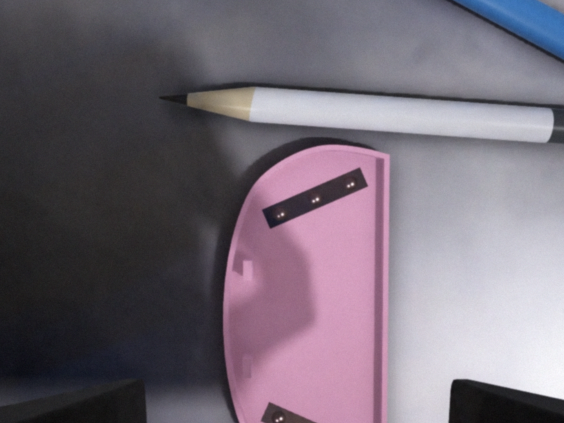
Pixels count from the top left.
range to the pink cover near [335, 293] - 14.5 cm
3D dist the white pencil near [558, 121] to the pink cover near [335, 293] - 5.8 cm
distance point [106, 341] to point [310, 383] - 4.5 cm
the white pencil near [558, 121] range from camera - 13.9 cm
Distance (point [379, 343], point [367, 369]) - 0.6 cm
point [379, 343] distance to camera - 14.4 cm
